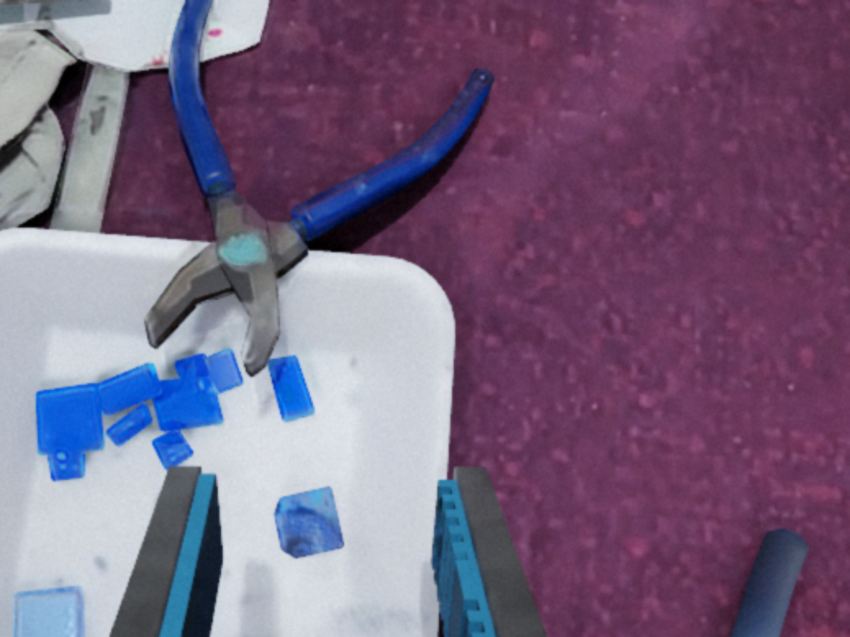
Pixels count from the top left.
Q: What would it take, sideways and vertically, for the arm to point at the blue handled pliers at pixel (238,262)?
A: left: 2.6 centimetres / up: 1.5 centimetres
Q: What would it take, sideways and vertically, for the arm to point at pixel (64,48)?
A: left: 9.5 centimetres / up: 6.7 centimetres
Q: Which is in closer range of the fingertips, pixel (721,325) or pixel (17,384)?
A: pixel (17,384)
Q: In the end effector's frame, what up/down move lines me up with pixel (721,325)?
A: down: 1.4 centimetres
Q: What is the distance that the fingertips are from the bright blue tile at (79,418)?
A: 12.1 centimetres
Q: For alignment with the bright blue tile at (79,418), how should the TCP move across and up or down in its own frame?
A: left: 7.9 centimetres / down: 3.5 centimetres
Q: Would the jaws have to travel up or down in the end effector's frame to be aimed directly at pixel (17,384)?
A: down
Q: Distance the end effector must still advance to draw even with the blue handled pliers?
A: 9.3 centimetres
